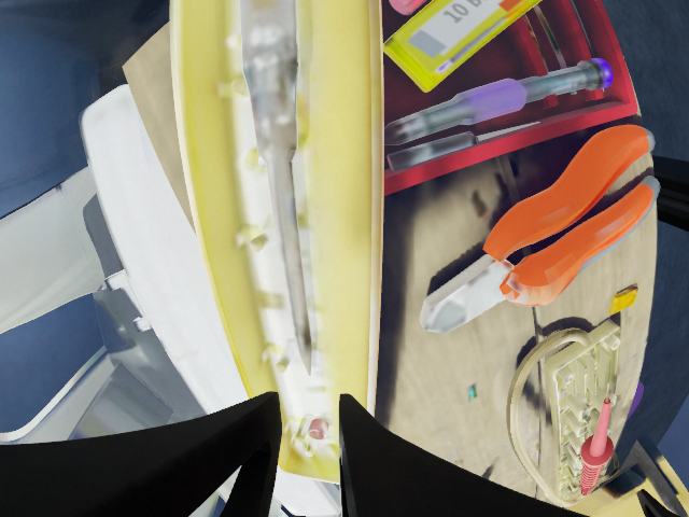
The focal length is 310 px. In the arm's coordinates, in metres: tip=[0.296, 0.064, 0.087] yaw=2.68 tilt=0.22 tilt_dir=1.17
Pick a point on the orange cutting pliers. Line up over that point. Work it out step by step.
Orange cutting pliers: pixel (524, 223)
Going straight down, the gripper lands at: (320, 313)
Offset right in the image ~ 0.081 m
Offset up in the image ~ 0.044 m
Image right, in the arm's axes = (cos(yaw), sin(yaw)) = (cos(2.68), sin(2.68)) = (-0.895, 0.445)
Image up, in the arm's axes = (-sin(yaw), cos(yaw)) = (-0.445, -0.895)
Move = offset right * image right + offset up * image up = 0.081 * (-0.895, 0.445) + 0.044 * (-0.445, -0.895) = (-0.092, -0.003) m
Target = tip + move = (0.296, 0.064) + (-0.092, -0.003) = (0.204, 0.061) m
Length of the move = sqrt((-0.092)**2 + (-0.003)**2) = 0.092 m
Lined up before the move (within 0.02 m)? 0.092 >= 0.02, so no
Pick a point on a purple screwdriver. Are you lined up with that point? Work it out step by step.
Purple screwdriver: pixel (488, 101)
Going straight down, the gripper lands at: (320, 313)
Offset right in the image ~ 0.064 m
Offset up in the image ~ 0.090 m
Image right, in the arm's axes = (cos(yaw), sin(yaw)) = (cos(2.68), sin(2.68)) = (-0.895, 0.445)
Image up, in the arm's axes = (-sin(yaw), cos(yaw)) = (-0.445, -0.895)
Move = offset right * image right + offset up * image up = 0.064 * (-0.895, 0.445) + 0.090 * (-0.445, -0.895) = (-0.097, -0.052) m
Target = tip + move = (0.296, 0.064) + (-0.097, -0.052) = (0.199, 0.012) m
Length of the move = sqrt((-0.097)**2 + (-0.052)**2) = 0.110 m
Lined up (within 0.02 m)? 0.110 >= 0.02, so no
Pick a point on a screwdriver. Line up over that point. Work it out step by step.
Screwdriver: pixel (267, 77)
Going straight down, the gripper lands at: (320, 313)
Offset right in the image ~ -0.013 m
Offset up in the image ~ 0.091 m
Image right, in the arm's axes = (cos(yaw), sin(yaw)) = (cos(2.68), sin(2.68)) = (-0.895, 0.445)
Image up, in the arm's axes = (-sin(yaw), cos(yaw)) = (-0.445, -0.895)
Move = offset right * image right + offset up * image up = -0.013 * (-0.895, 0.445) + 0.091 * (-0.445, -0.895) = (-0.029, -0.087) m
Target = tip + move = (0.296, 0.064) + (-0.029, -0.087) = (0.267, -0.023) m
Length of the move = sqrt((-0.029)**2 + (-0.087)**2) = 0.092 m
Lined up before the move (within 0.02 m)? 0.092 >= 0.02, so no
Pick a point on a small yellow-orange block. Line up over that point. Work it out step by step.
Small yellow-orange block: pixel (618, 298)
Going straight down, the gripper lands at: (320, 313)
Offset right in the image ~ 0.184 m
Offset up in the image ~ -0.004 m
Image right, in the arm's axes = (cos(yaw), sin(yaw)) = (cos(2.68), sin(2.68)) = (-0.895, 0.445)
Image up, in the arm's axes = (-sin(yaw), cos(yaw)) = (-0.445, -0.895)
Move = offset right * image right + offset up * image up = 0.184 * (-0.895, 0.445) + (-0.004) * (-0.445, -0.895) = (-0.163, 0.085) m
Target = tip + move = (0.296, 0.064) + (-0.163, 0.085) = (0.133, 0.149) m
Length of the move = sqrt((-0.163)**2 + 0.085**2) = 0.184 m
Lined up before the move (within 0.02 m)? 0.184 >= 0.02, so no
